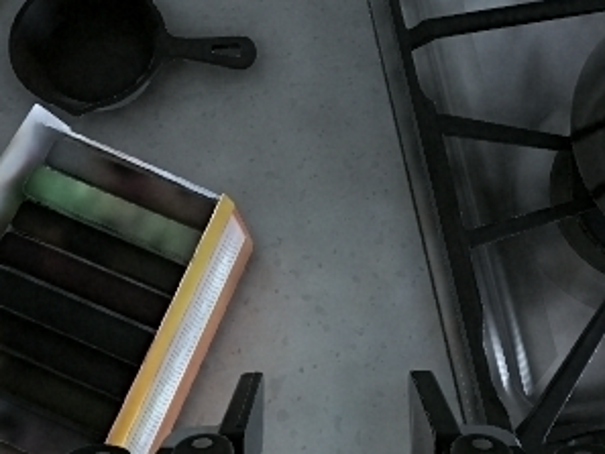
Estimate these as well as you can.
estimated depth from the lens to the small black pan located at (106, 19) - 0.37 metres
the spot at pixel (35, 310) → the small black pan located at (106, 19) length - 0.23 metres
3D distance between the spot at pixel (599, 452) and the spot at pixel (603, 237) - 0.27 metres
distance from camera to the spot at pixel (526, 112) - 0.40 metres
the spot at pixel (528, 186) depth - 0.38 metres
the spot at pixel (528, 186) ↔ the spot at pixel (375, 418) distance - 0.19 metres
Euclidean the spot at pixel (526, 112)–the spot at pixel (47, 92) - 0.32 metres
